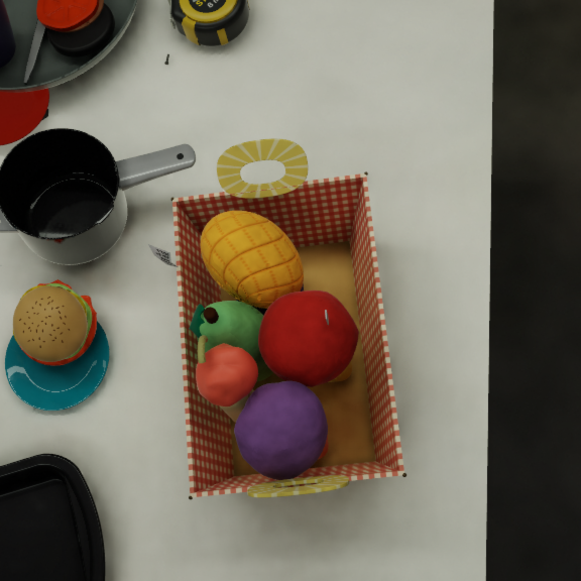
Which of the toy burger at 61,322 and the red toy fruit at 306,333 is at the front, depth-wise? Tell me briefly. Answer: That would be the red toy fruit.
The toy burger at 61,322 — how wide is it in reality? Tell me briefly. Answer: Somewhere near 0.076m.
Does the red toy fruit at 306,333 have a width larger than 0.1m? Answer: No.
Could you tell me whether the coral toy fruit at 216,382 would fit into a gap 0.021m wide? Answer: No.
